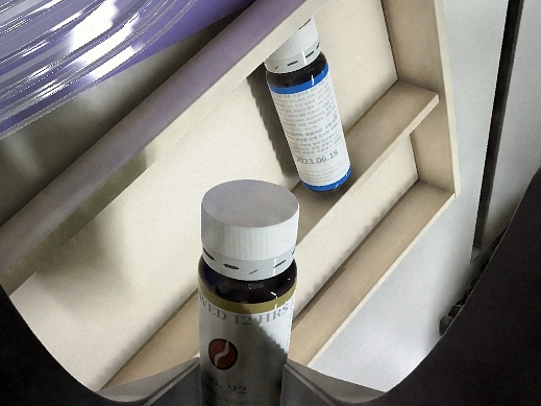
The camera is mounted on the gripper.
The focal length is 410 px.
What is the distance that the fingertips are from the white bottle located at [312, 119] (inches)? about 3.7 in
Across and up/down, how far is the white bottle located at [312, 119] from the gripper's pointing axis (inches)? 1.1 in to the right, 2.3 in up
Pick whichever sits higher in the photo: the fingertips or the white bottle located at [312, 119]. the white bottle located at [312, 119]
